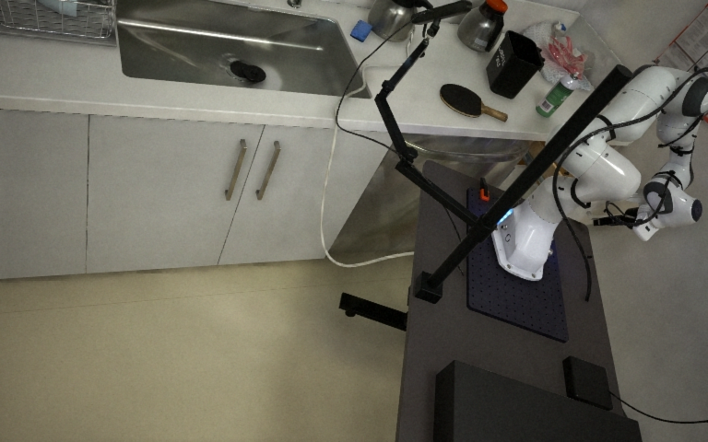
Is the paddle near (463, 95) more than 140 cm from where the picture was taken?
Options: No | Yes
Yes
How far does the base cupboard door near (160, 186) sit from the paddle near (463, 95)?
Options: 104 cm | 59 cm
104 cm
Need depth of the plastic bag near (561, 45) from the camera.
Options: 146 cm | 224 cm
224 cm
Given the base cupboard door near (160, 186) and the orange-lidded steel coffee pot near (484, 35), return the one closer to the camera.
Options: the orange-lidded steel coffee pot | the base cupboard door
the base cupboard door
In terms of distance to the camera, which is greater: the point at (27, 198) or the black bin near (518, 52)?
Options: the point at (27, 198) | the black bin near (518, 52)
the black bin near (518, 52)
